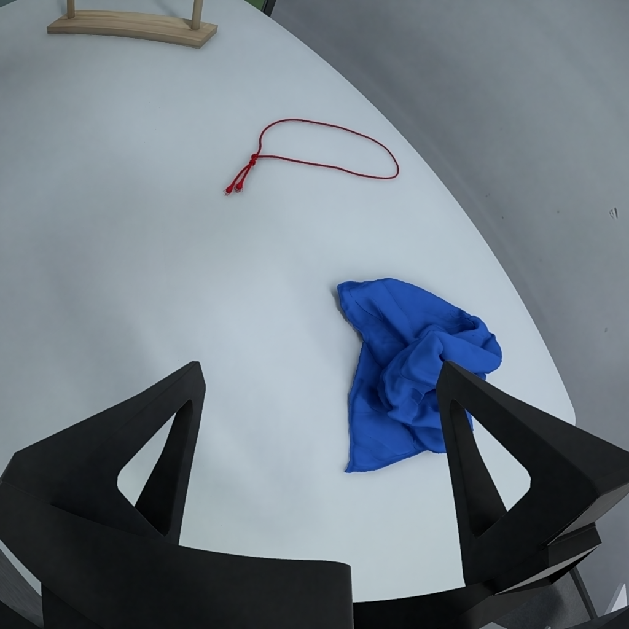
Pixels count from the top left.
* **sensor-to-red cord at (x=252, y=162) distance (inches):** 13.3
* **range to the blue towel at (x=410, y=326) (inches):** 13.4
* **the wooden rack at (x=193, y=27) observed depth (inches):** 14.3
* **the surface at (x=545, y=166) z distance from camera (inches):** 23.5
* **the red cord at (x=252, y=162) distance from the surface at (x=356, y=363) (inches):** 10.0
